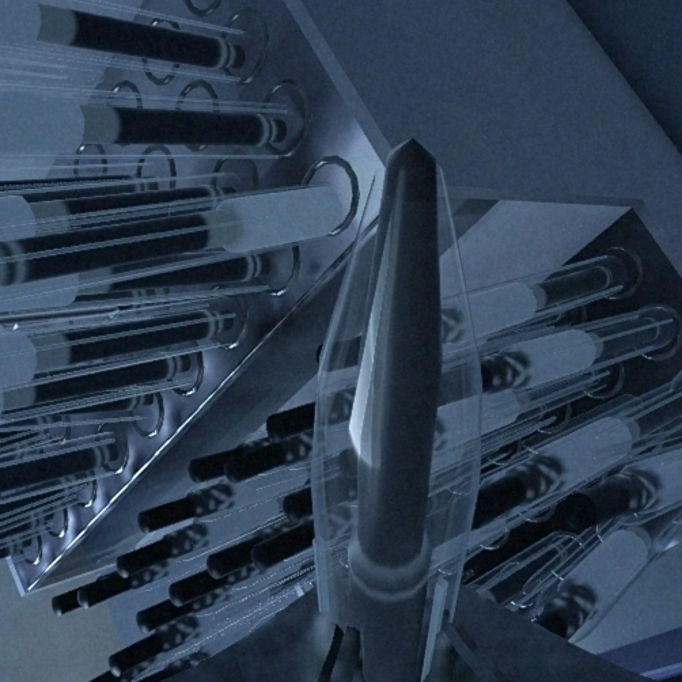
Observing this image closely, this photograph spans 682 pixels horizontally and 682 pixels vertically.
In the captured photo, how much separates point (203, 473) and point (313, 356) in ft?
0.12

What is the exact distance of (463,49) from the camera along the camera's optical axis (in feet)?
0.62

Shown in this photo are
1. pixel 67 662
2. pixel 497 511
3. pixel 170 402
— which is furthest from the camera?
pixel 67 662

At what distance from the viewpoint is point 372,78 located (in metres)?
0.15

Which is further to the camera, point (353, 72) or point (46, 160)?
point (46, 160)

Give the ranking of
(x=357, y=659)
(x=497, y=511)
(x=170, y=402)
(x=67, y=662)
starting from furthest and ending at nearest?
(x=67, y=662), (x=170, y=402), (x=497, y=511), (x=357, y=659)

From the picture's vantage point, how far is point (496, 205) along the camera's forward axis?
172 mm

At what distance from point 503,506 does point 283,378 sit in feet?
0.25

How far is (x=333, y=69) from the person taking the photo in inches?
5.85

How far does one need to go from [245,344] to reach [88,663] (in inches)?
32.52

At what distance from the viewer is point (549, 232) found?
199 mm

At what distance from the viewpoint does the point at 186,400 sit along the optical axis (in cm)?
18.8

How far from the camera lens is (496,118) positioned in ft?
0.59

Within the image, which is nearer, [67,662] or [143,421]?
[143,421]

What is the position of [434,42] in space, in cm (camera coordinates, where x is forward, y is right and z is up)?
(18.1, 2.0, 6.5)

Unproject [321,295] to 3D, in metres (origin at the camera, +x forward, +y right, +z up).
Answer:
(0.169, -0.004, 0.009)

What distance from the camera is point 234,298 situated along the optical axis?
0.569ft

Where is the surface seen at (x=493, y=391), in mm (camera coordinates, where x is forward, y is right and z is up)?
(150, 27, -9)

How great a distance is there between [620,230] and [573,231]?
0.051 ft

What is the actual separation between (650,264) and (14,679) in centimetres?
81.6

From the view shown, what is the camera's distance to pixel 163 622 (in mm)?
210

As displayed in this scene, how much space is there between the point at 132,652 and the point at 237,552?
56mm
